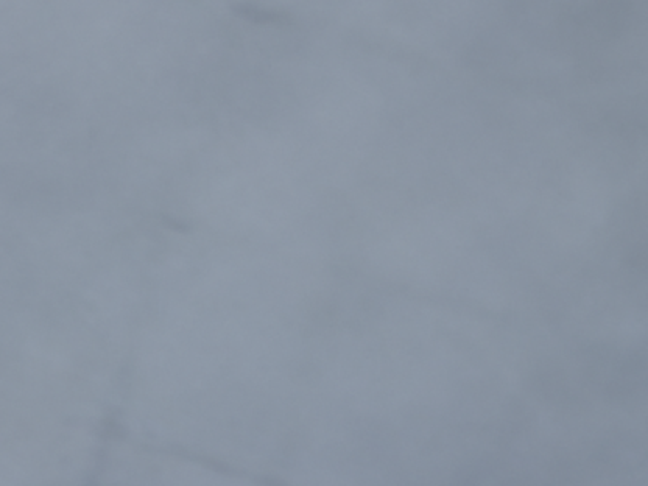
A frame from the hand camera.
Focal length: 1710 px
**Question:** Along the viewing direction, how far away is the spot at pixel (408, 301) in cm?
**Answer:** about 18.0 centimetres

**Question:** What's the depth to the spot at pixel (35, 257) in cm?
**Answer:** about 18.8 centimetres

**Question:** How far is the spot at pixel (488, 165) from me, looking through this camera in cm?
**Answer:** about 17.9 centimetres

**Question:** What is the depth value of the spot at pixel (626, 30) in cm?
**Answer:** about 17.7 centimetres

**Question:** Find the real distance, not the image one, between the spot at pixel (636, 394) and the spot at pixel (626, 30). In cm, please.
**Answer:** about 3.8 centimetres

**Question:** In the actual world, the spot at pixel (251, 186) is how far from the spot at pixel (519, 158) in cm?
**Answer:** about 2.9 centimetres

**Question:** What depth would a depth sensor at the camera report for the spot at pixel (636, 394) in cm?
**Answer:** about 17.4 centimetres

